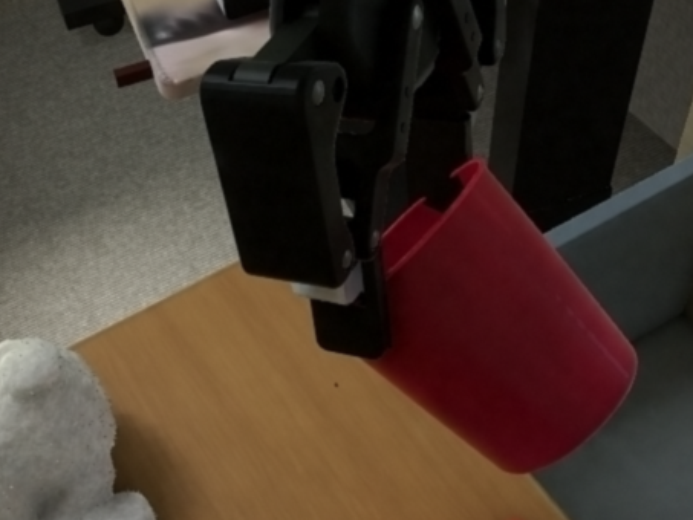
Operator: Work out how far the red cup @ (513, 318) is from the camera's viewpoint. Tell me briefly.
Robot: Looks like 307 millimetres.
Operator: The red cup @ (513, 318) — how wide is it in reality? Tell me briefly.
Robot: Around 62 millimetres across.
